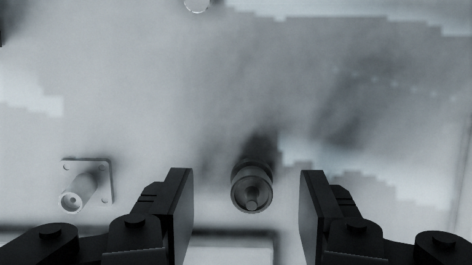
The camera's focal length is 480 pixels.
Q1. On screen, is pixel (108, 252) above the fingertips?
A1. no

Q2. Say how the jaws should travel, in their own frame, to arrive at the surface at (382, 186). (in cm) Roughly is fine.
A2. 5 to the right / 0 up / 1 forward

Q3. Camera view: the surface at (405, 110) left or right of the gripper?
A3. right

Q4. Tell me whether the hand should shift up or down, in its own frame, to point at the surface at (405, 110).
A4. up

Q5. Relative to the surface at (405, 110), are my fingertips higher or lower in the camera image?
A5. lower

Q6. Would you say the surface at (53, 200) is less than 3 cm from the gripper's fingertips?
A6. no

